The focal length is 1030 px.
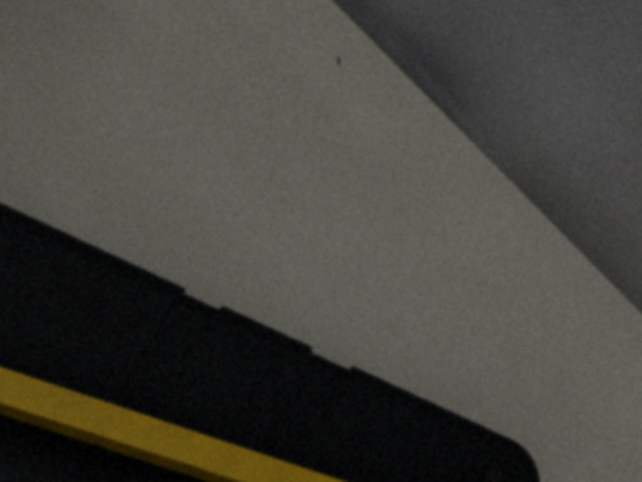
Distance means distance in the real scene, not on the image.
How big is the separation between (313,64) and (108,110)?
83 mm

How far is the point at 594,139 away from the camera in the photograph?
0.366 meters

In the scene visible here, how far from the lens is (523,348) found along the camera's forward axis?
362 mm

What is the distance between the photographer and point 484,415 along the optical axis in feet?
1.122

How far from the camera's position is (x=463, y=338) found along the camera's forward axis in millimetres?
358

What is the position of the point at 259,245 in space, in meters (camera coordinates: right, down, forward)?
(-0.020, 0.002, 0.360)

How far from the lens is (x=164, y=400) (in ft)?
0.843

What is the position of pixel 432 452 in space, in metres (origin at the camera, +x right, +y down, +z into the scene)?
(0.029, 0.055, 0.264)

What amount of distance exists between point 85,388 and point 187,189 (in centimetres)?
12.5

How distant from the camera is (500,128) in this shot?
0.402 metres

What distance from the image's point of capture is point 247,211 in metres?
0.367

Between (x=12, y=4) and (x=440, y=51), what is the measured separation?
158 mm

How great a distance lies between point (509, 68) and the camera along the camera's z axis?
1.263ft

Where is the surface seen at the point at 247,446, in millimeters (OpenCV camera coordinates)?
(-17, 50, 253)

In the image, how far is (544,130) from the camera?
0.383m
